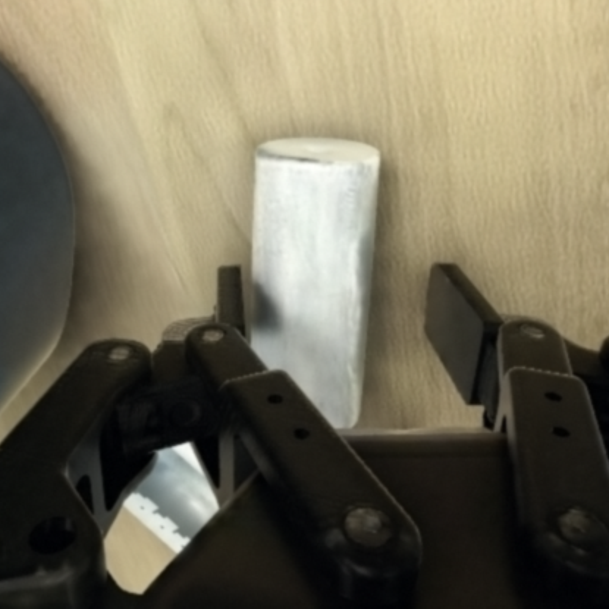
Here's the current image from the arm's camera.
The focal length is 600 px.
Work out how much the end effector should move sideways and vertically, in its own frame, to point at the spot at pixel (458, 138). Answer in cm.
3.3 centimeters to the right / 4.2 centimeters up
